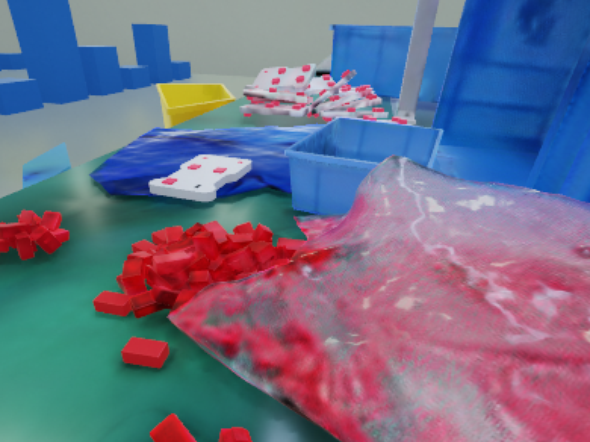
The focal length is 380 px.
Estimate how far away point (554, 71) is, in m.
0.533
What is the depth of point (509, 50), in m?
0.534
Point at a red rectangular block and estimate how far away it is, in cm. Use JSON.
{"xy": [139, 345], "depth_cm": 19.6}
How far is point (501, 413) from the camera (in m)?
0.126
